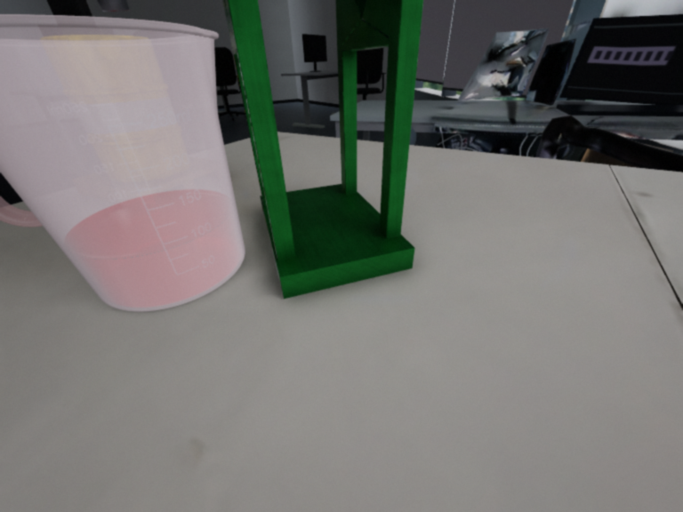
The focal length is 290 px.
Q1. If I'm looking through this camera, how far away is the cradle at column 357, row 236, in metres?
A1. Around 0.141 m.

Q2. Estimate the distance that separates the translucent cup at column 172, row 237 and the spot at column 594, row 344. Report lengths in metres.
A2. Around 0.154 m.

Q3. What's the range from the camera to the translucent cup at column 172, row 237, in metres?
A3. Around 0.104 m.

